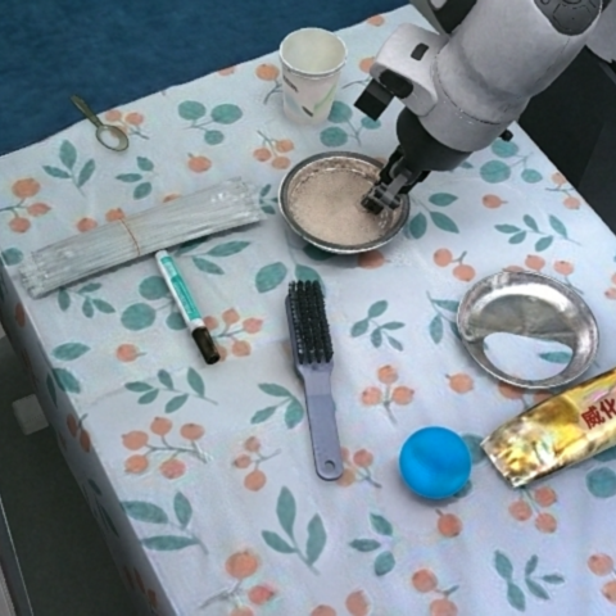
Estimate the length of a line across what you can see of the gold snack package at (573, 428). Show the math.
Actual span: about 6.4 cm
Edges: (557, 394), (587, 458)
Apparent span = sqrt((587 - 557)^2 + (458 - 394)^2) = 71 px
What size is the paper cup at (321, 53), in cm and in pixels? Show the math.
Actual span: about 7.3 cm
Edges: (279, 53), (347, 53)
Apparent span = 347 - 279 = 68 px
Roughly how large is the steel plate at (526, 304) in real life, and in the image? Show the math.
Actual span: about 13.6 cm
Edges: (458, 329), (597, 329)
Apparent span = 597 - 458 = 139 px
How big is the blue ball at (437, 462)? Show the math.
Actual span: about 6.2 cm
Edges: (399, 462), (471, 462)
Apparent span = 471 - 399 = 72 px
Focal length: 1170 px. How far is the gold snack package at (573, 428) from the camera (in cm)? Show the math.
Distance from the camera = focal length * actual span / apparent span = 1170 * 6.4 / 71 = 105.5 cm
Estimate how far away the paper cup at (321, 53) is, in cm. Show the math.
Distance from the camera = focal length * actual span / apparent span = 1170 * 7.3 / 68 = 125.6 cm
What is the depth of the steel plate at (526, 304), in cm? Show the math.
Distance from the camera = focal length * actual span / apparent span = 1170 * 13.6 / 139 = 114.5 cm
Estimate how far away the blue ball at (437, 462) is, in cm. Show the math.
Distance from the camera = focal length * actual span / apparent span = 1170 * 6.2 / 72 = 100.8 cm
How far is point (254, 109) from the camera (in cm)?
131.3
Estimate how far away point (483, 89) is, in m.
0.96
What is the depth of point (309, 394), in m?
1.09
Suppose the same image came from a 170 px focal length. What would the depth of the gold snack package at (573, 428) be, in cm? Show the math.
Distance from the camera = focal length * actual span / apparent span = 170 * 6.4 / 71 = 15.3 cm
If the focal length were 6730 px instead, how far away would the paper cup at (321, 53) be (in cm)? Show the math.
Distance from the camera = focal length * actual span / apparent span = 6730 * 7.3 / 68 = 722.5 cm
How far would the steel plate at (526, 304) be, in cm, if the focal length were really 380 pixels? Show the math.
Distance from the camera = focal length * actual span / apparent span = 380 * 13.6 / 139 = 37.2 cm
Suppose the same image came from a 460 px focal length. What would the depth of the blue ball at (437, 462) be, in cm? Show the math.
Distance from the camera = focal length * actual span / apparent span = 460 * 6.2 / 72 = 39.6 cm
